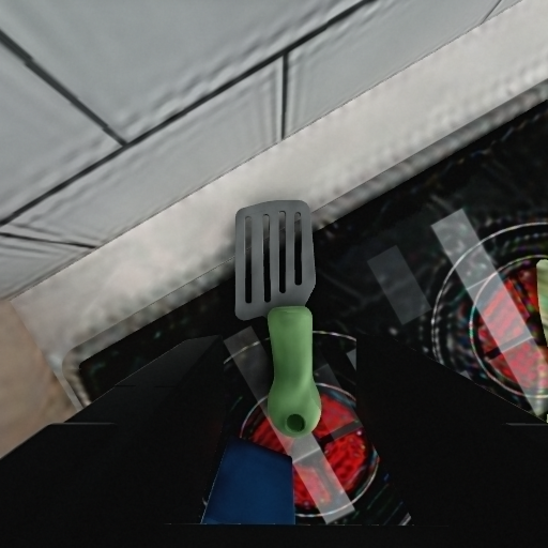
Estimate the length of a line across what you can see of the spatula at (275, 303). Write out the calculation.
Real size ≈ 8.6 cm
Endpoints: (271, 201), (280, 432)
Apparent size = √((280 − 271)² + (432 − 201)²) = 231 px
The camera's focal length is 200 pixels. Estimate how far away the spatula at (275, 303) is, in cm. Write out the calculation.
Depth = focal length × real size / apparent size = 200 × 8.6 / 231 = 7.4 cm
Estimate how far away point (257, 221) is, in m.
0.080
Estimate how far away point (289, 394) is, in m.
0.072
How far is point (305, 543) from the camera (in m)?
0.022
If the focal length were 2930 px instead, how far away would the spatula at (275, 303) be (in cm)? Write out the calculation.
Depth = focal length × real size / apparent size = 2930 × 8.6 / 231 = 109.1 cm
